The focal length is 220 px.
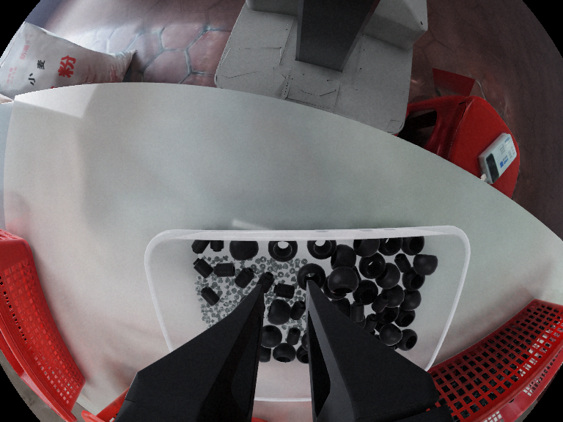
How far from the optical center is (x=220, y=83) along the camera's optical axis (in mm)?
473

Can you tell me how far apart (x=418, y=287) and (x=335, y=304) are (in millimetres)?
61

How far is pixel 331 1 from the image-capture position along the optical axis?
0.732 feet

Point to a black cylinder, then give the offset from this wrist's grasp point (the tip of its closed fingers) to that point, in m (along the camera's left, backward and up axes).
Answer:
(287, 290), offset (-0.002, -0.025, -0.009)

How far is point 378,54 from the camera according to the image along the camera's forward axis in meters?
0.443

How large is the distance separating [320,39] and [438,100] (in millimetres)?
360

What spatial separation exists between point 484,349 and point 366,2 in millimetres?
477

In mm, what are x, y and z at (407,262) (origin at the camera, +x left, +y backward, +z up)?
(-85, -129, -35)

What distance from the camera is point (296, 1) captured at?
0.365 meters

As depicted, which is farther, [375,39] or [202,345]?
[375,39]

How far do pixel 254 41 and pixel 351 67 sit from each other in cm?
25.9

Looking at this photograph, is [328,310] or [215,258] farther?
[215,258]

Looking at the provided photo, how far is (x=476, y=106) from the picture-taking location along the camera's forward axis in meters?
0.314

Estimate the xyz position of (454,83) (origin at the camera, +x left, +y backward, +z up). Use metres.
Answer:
(-0.460, -0.390, 0.339)

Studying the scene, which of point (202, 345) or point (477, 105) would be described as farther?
point (477, 105)

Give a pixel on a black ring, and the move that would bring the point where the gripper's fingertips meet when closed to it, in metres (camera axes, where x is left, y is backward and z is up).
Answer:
(275, 254), offset (0.005, -0.020, 0.015)

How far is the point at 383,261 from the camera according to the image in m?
0.124

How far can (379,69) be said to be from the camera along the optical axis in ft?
1.480

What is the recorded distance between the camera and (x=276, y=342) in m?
0.132
